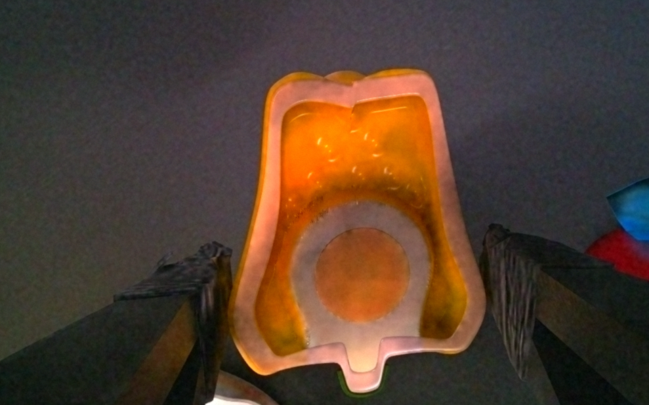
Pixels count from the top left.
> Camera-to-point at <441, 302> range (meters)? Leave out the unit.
0.142
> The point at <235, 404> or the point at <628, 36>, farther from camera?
point at <235, 404>
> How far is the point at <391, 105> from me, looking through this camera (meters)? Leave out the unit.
0.135
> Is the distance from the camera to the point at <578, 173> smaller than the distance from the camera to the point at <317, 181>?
no
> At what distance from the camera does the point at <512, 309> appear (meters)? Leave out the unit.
0.128
